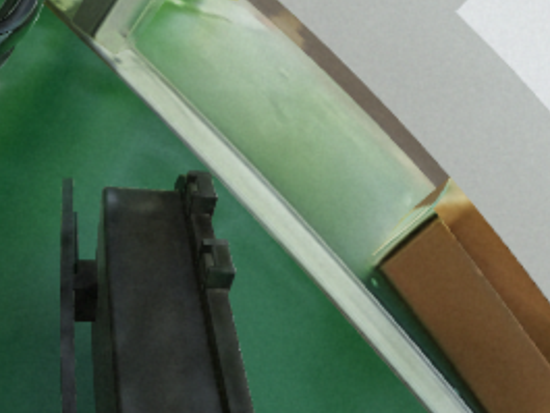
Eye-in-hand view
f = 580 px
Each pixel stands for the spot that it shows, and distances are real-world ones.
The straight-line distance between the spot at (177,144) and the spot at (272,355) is 17.8 centimetres.
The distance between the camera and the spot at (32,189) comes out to 28.8 centimetres.
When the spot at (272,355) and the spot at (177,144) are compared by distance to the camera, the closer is the spot at (272,355).
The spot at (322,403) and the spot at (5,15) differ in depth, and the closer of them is the spot at (5,15).
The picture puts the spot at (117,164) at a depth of 35.4 centimetres.
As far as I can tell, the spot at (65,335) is 14.6 centimetres from the camera.
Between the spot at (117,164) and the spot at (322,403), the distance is 19.2 centimetres.
